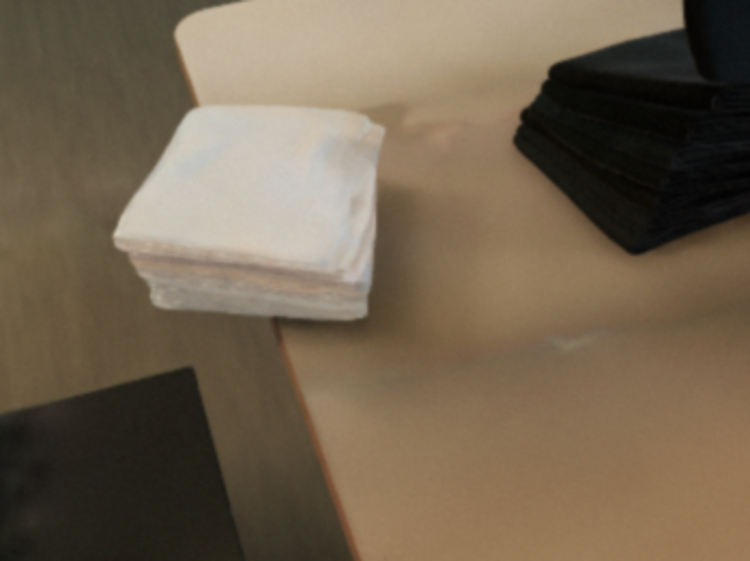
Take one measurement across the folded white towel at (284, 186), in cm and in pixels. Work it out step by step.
True span: about 14.9 cm
Edge pixels: (150, 172), (371, 195)
Span in the image = sqrt((371 - 150)^2 + (195 - 172)^2) = 222 px
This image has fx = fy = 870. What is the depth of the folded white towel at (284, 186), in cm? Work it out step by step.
Depth = focal length * true span / span in the image = 870 * 14.9 / 222 = 58.4 cm
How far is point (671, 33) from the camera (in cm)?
70.2
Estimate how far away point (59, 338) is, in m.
1.631
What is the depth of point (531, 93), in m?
0.782
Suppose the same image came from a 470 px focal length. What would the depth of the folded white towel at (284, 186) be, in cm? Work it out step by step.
Depth = focal length * true span / span in the image = 470 * 14.9 / 222 = 31.5 cm
